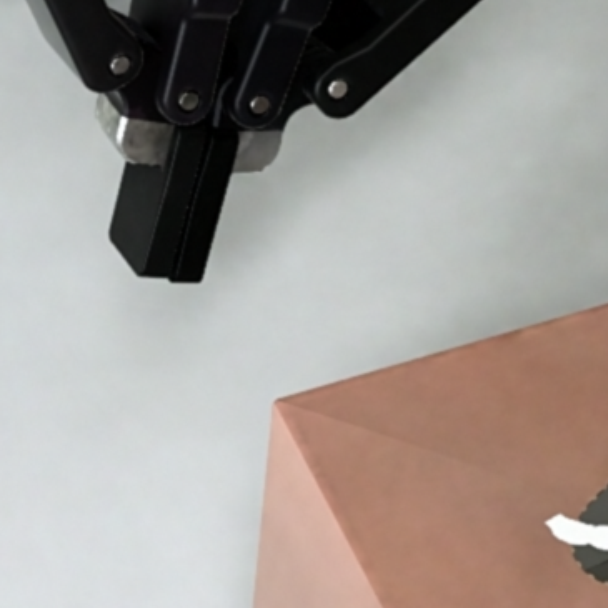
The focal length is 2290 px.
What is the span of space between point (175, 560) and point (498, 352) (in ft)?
0.456

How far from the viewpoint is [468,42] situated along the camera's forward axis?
0.690 m

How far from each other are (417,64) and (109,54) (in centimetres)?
23.0

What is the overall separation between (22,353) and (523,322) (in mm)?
135

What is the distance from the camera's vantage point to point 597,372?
448mm

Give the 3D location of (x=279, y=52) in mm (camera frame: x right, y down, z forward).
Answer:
(-5, -53, 482)

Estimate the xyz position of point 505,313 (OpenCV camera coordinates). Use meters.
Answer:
(0.055, 0.003, 0.619)

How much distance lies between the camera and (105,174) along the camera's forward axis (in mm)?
643

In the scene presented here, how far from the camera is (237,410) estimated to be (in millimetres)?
591

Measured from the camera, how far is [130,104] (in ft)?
1.576

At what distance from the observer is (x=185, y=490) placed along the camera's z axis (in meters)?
0.573

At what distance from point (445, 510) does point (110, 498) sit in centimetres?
16.5

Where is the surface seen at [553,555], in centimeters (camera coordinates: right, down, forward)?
(4.6, 4.6, 41.8)

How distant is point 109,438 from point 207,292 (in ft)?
0.185

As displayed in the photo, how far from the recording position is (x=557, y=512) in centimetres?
42.4

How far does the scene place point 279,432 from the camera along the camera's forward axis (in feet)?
1.446

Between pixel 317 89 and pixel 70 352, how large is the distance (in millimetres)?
139

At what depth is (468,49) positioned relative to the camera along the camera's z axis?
68.8 centimetres
